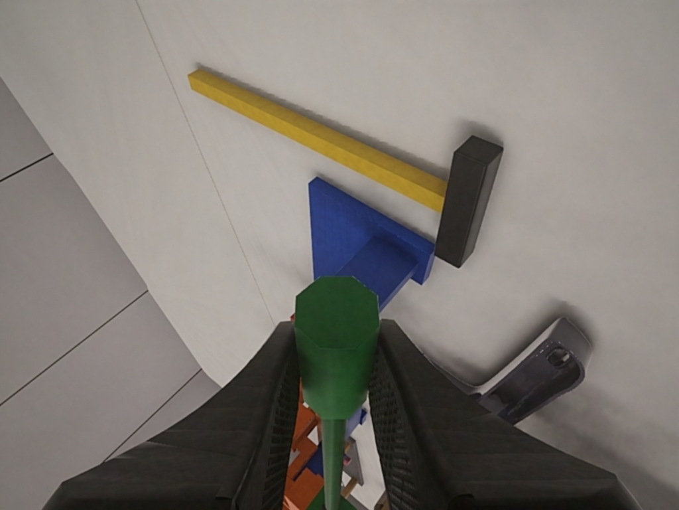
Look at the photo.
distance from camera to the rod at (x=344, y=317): 93mm
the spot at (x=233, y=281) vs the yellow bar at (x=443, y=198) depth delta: 373mm
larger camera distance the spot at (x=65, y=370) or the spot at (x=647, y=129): The spot at (x=65, y=370)
